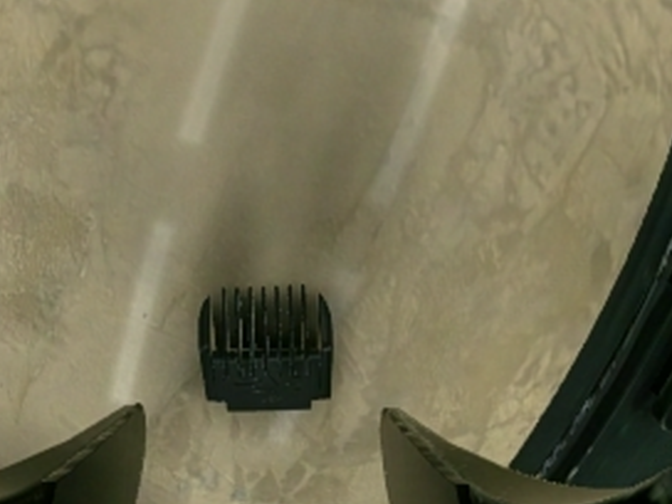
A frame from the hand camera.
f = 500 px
Along the gripper's axis, how far is the black comb attachment near [250, 366] ahead of the jaws? Tell me briefly. -> Around 3.2 cm forward.
Please estimate the fingertips' distance from the spot at pixel [151, 285]. Tell me briefly. -> Estimated at 6.9 cm.
Is the spot at pixel [55, 11] to your left, gripper-wise? True or false? -> true
How far forward must the end effector still travel before its fingertips draw level with the spot at pixel [55, 11]? Tell me briefly. -> I'd say 9.1 cm.
